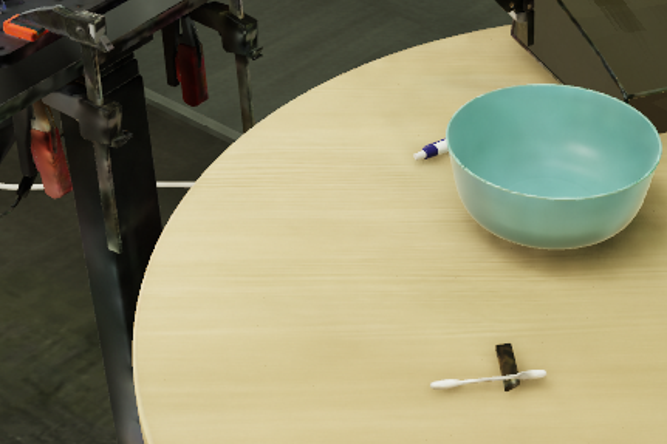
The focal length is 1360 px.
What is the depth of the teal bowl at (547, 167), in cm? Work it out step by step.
Actual span ≈ 16.5 cm
Edge pixels: (451, 166), (657, 166)
Span in pixels = 657 - 451 = 206 px
Depth = focal length · actual span / span in pixels = 1360 · 16.5 / 206 = 108.9 cm
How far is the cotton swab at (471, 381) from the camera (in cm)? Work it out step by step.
Actual span ≈ 8.1 cm
Edge pixels: (430, 386), (546, 373)
Span in pixels = √((546 - 430)² + (386 - 373)²) = 117 px
Depth = focal length · actual span / span in pixels = 1360 · 8.1 / 117 = 94.2 cm
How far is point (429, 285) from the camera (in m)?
1.03
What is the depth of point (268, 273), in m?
1.04
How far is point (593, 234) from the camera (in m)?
1.05
